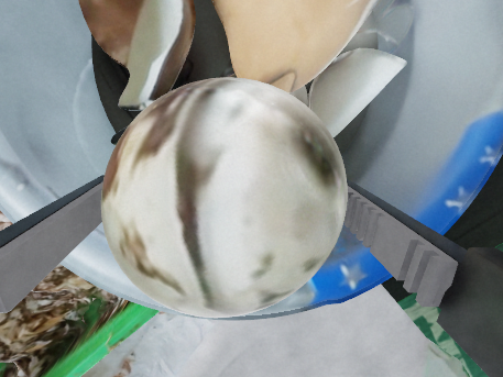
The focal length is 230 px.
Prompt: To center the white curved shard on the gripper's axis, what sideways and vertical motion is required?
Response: 4.2 inches to the right; 1.7 inches up

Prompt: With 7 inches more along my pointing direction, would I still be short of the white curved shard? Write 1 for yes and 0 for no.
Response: 0

